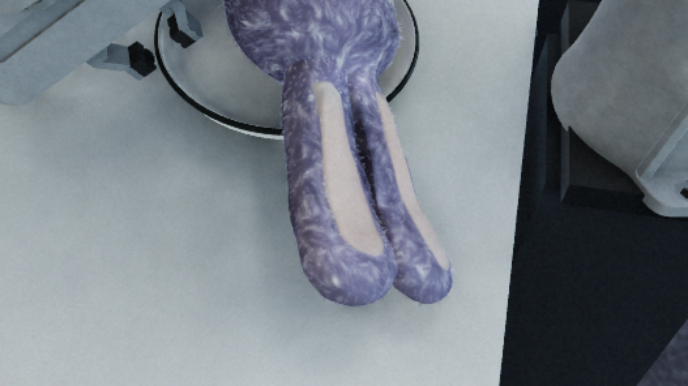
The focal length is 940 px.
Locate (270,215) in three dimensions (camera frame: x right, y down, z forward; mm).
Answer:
(-47, 15, 595)

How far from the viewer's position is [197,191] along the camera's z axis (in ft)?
1.976

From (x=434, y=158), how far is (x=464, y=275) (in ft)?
0.299

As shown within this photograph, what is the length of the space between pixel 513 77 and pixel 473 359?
22.6cm

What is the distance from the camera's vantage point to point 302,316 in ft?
1.818

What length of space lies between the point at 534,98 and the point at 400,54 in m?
0.128

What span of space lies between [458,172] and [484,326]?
0.113 metres

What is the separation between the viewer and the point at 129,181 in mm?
603

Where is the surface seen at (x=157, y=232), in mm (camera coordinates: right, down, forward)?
(-117, 25, 581)

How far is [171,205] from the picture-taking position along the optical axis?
0.594m

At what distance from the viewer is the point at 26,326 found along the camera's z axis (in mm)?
537

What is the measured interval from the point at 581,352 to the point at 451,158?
265 millimetres

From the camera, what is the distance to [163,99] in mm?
646

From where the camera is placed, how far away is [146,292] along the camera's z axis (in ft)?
1.824

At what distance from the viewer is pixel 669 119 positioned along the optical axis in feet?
1.853

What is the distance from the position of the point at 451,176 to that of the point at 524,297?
16.9 centimetres

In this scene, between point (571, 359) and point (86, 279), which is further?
point (571, 359)

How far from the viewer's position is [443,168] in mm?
626

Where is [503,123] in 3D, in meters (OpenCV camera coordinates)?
(0.108, -0.048, 0.652)
